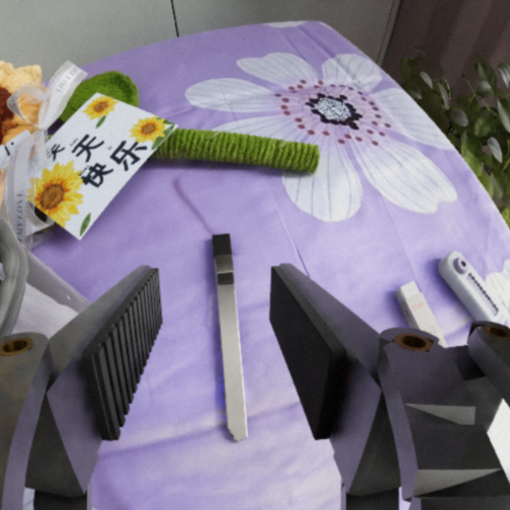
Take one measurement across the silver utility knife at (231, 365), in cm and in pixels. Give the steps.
True size ~ 13.0 cm
Opposite edges: (221, 233), (238, 442)
Size in the image = sqrt((238 - 221)**2 + (442 - 233)**2) = 210 px
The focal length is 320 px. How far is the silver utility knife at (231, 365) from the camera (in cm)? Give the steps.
Distance = focal length * true size / size in the image = 320 * 13.0 / 210 = 19.8 cm
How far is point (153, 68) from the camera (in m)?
0.303
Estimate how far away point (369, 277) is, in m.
0.199
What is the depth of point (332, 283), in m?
0.200
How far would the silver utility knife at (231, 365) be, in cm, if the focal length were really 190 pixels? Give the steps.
Distance = focal length * true size / size in the image = 190 * 13.0 / 210 = 11.8 cm
